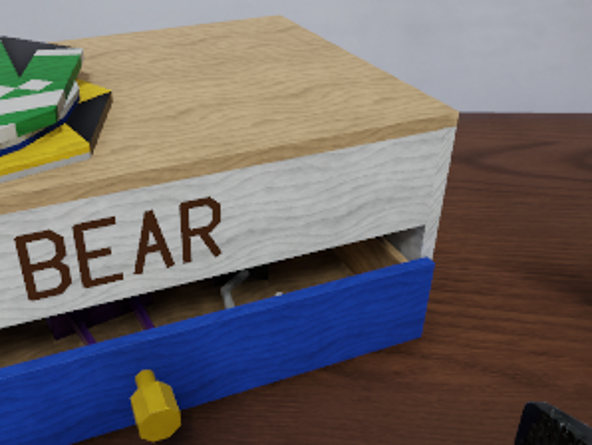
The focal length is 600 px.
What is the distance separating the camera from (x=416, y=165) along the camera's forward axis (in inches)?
11.36

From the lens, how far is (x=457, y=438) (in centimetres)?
30.1

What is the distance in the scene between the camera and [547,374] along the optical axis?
339mm

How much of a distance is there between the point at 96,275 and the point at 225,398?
107 mm

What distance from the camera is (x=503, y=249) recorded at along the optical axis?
0.433 metres

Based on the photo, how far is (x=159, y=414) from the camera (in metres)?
0.248

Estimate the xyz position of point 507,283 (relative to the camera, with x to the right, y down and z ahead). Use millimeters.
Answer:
(130, 37, 402)

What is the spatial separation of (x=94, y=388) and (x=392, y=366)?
0.518ft

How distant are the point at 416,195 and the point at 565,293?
0.506ft

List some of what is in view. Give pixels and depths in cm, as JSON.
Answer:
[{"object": "chest", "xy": [157, 181], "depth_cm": 23.1}]

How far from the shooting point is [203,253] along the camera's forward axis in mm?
260

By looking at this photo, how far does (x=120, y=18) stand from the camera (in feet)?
1.853

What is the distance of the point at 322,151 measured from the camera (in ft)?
0.853

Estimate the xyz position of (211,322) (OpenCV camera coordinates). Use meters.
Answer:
(-0.040, 0.045, 0.273)

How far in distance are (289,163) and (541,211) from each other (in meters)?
0.288
